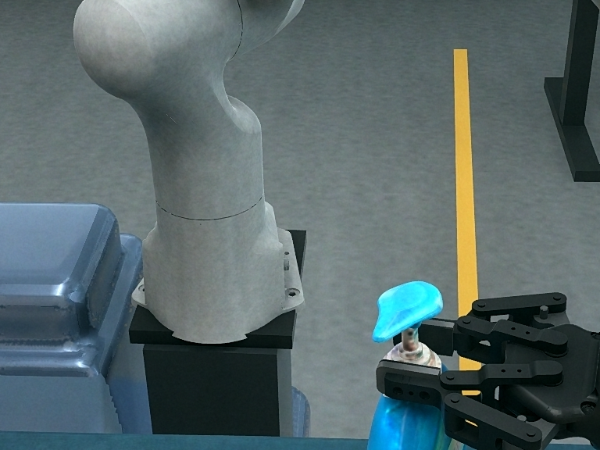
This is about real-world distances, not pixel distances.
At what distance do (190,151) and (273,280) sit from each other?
0.608ft

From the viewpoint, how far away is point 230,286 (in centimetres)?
109.1

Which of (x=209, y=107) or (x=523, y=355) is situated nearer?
(x=523, y=355)

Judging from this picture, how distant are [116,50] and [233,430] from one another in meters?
0.47

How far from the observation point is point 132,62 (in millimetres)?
896

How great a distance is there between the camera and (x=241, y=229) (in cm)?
106.8

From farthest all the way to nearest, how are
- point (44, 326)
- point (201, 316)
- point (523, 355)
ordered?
1. point (44, 326)
2. point (201, 316)
3. point (523, 355)

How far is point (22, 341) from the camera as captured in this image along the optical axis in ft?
3.91

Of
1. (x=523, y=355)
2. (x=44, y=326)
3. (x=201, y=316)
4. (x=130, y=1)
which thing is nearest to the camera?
(x=523, y=355)

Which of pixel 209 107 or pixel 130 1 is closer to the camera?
pixel 130 1

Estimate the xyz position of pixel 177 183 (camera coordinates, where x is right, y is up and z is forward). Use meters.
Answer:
(-0.117, 0.040, 1.033)

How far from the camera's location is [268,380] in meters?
1.13

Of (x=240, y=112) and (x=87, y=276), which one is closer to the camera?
(x=240, y=112)

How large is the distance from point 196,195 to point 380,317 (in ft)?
1.46

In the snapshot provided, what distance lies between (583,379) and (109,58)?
1.581ft

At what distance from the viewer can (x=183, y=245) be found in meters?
1.07

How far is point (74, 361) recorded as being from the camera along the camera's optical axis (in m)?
1.18

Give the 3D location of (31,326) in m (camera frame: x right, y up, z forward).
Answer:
(-0.293, -0.111, 1.182)

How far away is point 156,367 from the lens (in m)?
1.13

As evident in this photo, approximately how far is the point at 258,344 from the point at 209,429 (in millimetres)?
126

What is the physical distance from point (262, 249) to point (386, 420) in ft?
1.52

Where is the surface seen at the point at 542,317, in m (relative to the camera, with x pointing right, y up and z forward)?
(0.151, -0.058, 0.673)

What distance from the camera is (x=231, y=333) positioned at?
1109mm
